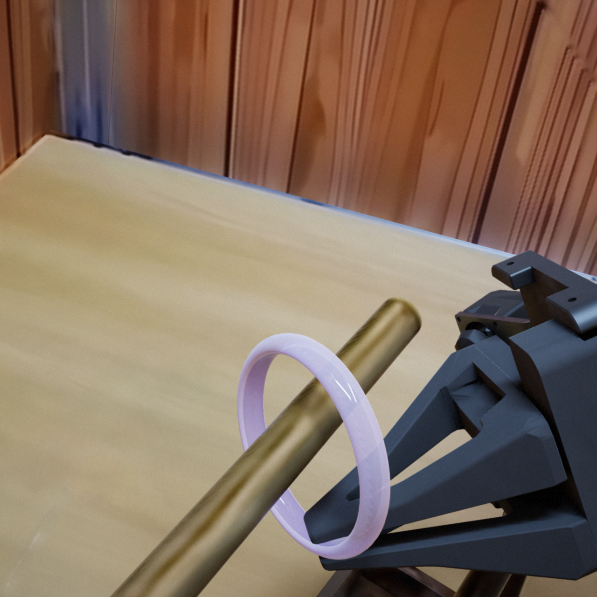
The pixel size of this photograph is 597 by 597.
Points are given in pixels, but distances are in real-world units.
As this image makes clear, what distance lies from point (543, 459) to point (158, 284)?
0.49 m

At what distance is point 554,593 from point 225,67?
1.749 feet

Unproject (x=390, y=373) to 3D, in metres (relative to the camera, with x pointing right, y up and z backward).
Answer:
(0.066, -0.054, -0.648)

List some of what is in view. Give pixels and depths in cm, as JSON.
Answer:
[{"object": "lavender bangle bracelet", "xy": [374, 496], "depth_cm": 24.2}]

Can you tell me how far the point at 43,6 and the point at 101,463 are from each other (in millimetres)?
433

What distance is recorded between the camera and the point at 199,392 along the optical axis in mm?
614

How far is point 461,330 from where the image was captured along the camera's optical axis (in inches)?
14.61

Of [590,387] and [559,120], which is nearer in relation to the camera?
[590,387]

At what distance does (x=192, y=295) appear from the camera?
69.2cm

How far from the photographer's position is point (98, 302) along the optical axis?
0.67 metres

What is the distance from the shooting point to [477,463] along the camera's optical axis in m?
0.25

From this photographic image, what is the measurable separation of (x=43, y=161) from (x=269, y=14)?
0.795 feet

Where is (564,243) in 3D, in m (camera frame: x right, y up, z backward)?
(0.244, 0.050, -0.824)

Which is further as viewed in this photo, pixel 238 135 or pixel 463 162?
pixel 238 135

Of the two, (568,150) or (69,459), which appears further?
(568,150)

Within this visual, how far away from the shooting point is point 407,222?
2.826 ft

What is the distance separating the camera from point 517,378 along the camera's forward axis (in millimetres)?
268

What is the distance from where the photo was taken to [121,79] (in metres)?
0.86
